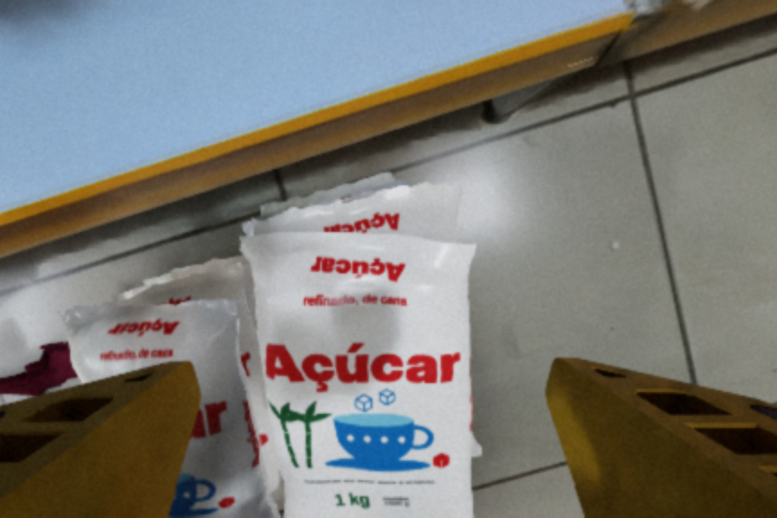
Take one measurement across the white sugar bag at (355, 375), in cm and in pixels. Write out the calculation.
Real size ≈ 13.7 cm
Opposite edges: (262, 375), (469, 375)
Apparent size = 469 − 262 = 207 px
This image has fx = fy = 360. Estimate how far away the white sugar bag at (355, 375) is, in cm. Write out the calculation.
Distance = focal length × real size / apparent size = 360 × 13.7 / 207 = 23.8 cm
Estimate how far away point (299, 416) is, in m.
0.237
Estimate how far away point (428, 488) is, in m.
0.251
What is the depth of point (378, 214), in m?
0.253
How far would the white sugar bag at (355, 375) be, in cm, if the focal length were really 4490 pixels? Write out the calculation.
Distance = focal length × real size / apparent size = 4490 × 13.7 / 207 = 297.2 cm
